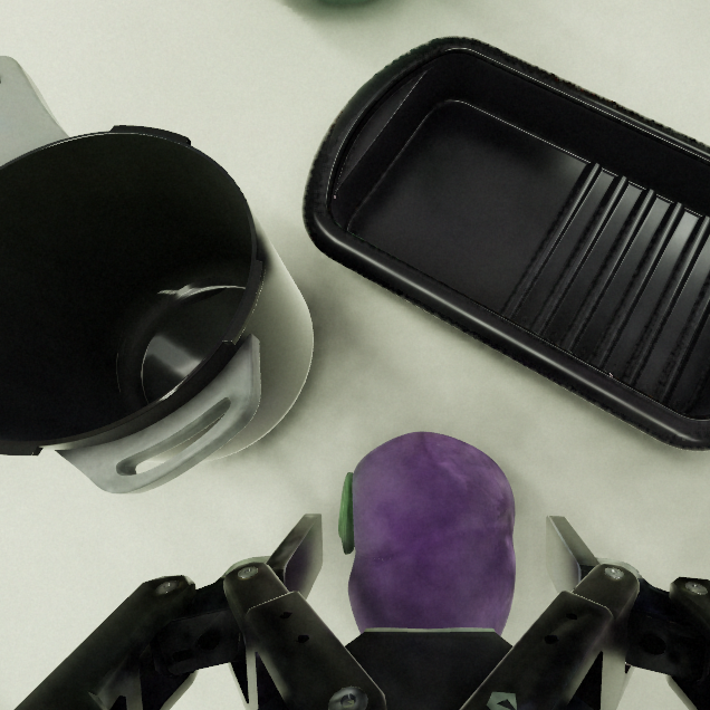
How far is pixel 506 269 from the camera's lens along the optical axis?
20.7 cm

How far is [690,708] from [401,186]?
0.810 feet

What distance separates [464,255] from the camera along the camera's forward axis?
0.703ft

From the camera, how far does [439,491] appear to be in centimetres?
13.1

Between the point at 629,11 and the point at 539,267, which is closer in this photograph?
the point at 539,267

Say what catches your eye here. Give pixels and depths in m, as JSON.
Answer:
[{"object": "black baking tray", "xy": [652, 246], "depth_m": 0.192}, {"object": "saucepan", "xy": [85, 337], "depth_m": 0.221}, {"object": "purple toy vegetable", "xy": [429, 573], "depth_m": 0.119}]

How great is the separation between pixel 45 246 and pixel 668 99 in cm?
33.8

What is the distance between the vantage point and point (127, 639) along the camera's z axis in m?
0.09

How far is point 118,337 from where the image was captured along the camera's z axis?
23.6cm

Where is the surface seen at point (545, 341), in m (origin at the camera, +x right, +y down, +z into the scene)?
(0.087, -0.006, 0.162)

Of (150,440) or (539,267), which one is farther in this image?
(539,267)

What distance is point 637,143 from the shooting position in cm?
19.0

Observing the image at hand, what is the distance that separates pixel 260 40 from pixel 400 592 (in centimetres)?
33.2

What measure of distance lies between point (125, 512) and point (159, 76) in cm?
26.3

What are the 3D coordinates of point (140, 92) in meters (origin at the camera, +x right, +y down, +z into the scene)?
(-0.121, -0.160, 0.296)

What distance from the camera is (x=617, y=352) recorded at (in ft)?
0.59

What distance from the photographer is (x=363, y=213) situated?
0.23 m
